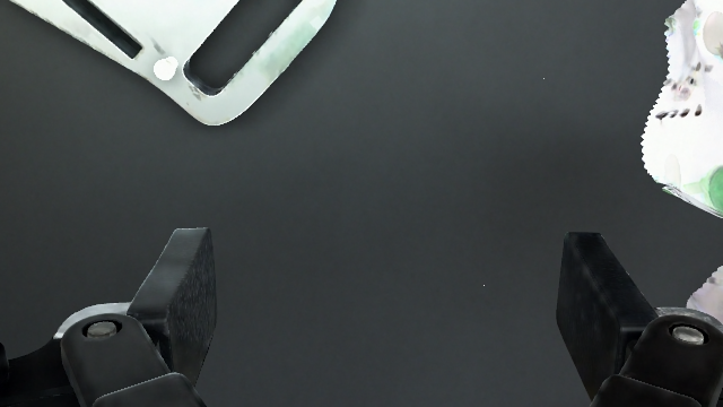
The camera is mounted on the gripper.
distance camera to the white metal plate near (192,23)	458 mm
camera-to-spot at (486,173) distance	523 mm
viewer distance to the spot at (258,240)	537 mm
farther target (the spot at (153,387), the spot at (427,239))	The spot at (427,239)
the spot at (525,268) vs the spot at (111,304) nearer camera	The spot at (111,304)
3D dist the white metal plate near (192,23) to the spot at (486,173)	222 mm
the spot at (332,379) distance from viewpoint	584 mm
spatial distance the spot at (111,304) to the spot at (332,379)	474 mm
